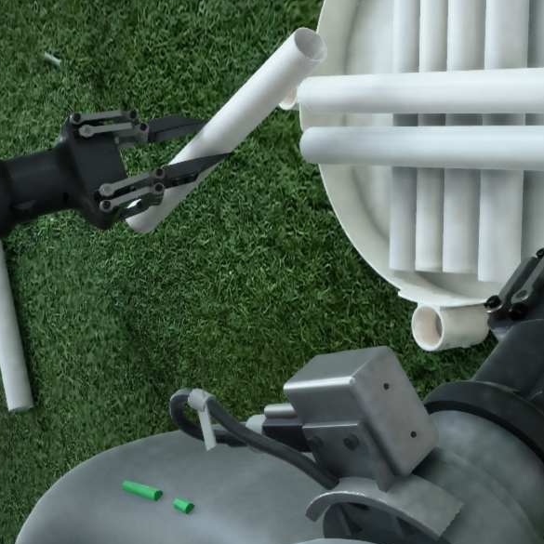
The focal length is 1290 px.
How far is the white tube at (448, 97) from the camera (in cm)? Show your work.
True span ≈ 2.9 cm
Edge pixels: (448, 71), (448, 113)
Span in the image = 113 − 71 = 42 px
Distance = focal length × true span ÷ span in the image = 1290 × 2.9 ÷ 42 = 89.1 cm
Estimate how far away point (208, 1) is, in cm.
123.3
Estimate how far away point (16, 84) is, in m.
1.539
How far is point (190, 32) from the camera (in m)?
1.260
